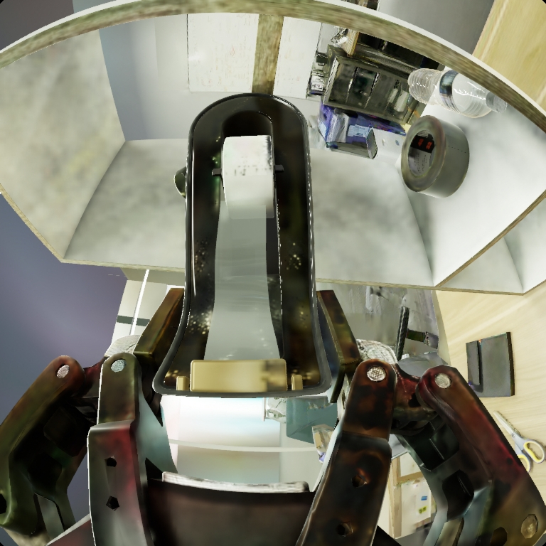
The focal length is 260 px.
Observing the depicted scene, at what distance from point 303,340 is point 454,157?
1.187 feet

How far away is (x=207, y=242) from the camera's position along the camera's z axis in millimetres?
104

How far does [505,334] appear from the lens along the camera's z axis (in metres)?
0.43

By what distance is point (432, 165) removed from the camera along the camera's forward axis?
308mm

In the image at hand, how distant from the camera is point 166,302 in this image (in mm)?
90

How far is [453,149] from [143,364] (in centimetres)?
40.4

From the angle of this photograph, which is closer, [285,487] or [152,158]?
[285,487]

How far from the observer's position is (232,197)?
0.10 meters

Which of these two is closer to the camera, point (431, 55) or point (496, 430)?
point (496, 430)

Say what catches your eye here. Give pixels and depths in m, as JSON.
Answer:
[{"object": "thick round ring", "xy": [456, 165], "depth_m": 0.284}, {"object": "black flat square box", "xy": [498, 359], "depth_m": 0.442}, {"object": "yellow handled scissors", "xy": [517, 439], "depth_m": 0.319}]

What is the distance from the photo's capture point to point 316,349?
0.243ft

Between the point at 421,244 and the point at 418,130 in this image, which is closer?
the point at 418,130

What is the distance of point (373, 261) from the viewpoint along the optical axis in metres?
0.37

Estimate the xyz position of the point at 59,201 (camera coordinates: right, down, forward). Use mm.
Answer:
(-312, -104, 288)

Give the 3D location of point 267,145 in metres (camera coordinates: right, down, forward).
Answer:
(-0.002, -0.052, 0.100)

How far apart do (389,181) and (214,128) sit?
45.1cm

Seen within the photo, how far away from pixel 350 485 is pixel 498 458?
0.124 ft

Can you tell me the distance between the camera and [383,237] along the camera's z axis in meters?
0.40
